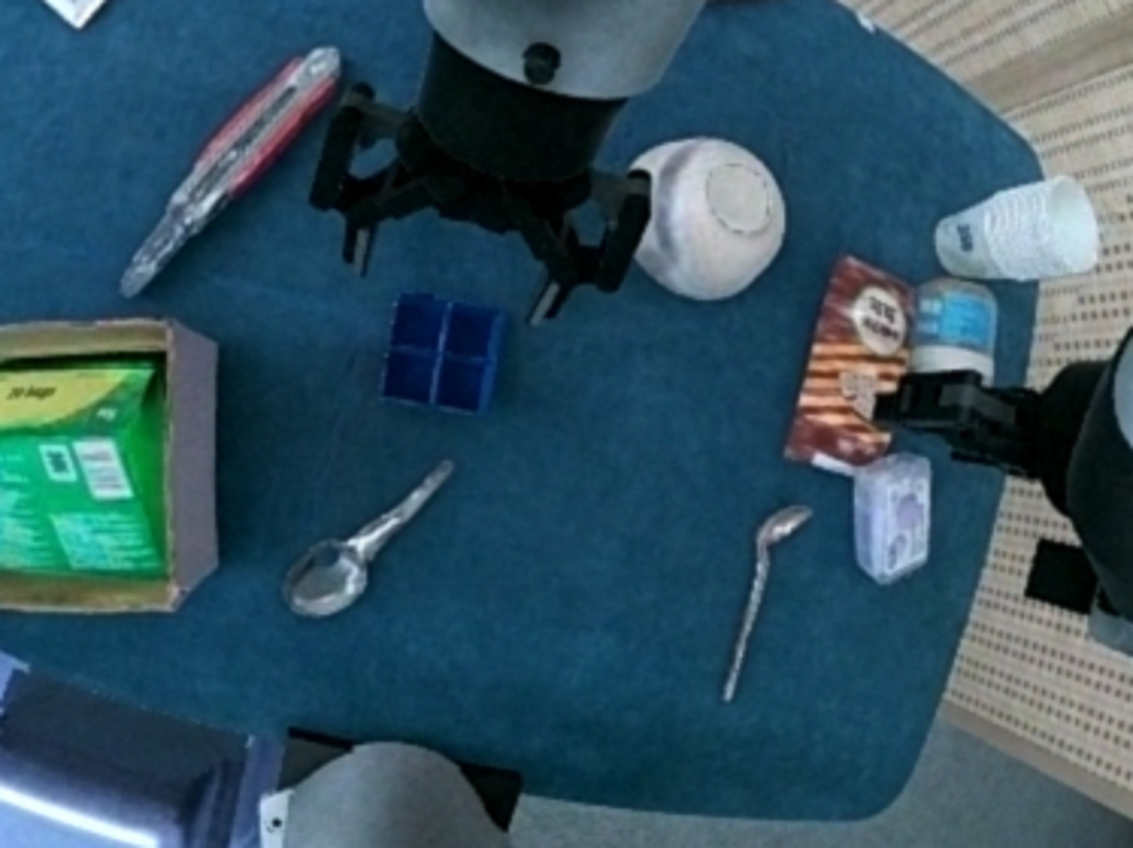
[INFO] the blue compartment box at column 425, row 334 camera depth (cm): 43
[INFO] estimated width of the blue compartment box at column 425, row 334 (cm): 6
